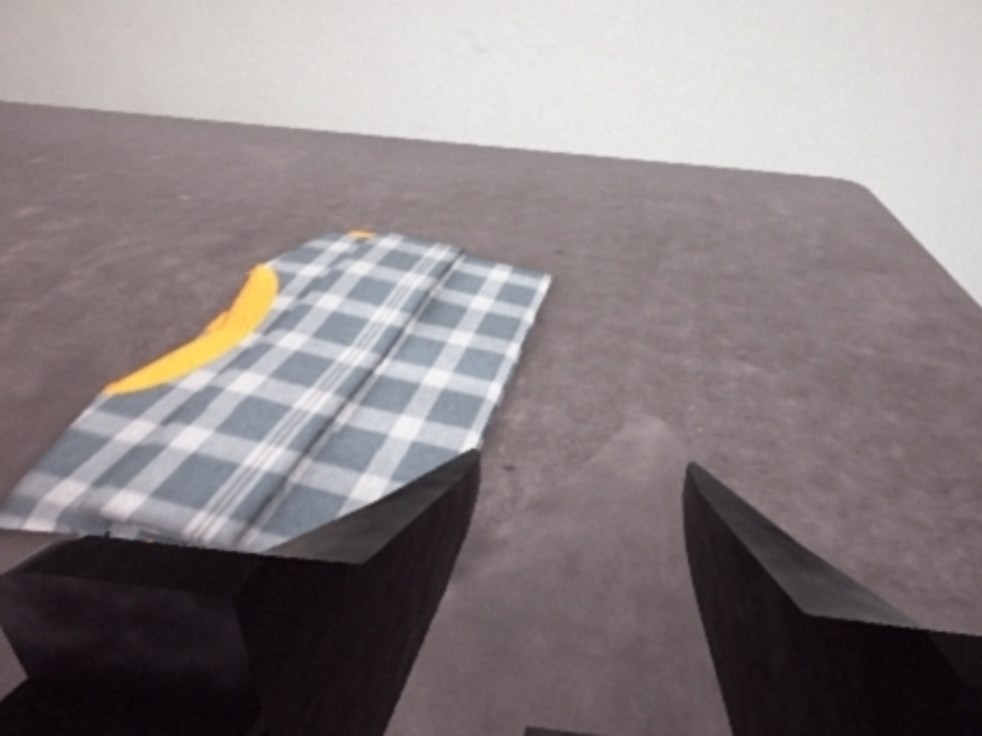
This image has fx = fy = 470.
> The spot at pixel <911, 410>: nearer than 0.46 metres to the end effector's fingertips?
yes
> Is the arm lined up on the spot at pixel <549, 321>, give or take 0.02 metres?
no
> Along the approach direction, how far must the gripper still advance to reach the spot at pixel <549, 321>? Reply in plain English.
It's 0.229 metres.
> How far off is the spot at pixel <723, 715> from the fingertips in each gripper direction? Reply in plain English.
You'd move 0.055 metres to the right, 0.109 metres down and 0.013 metres forward.
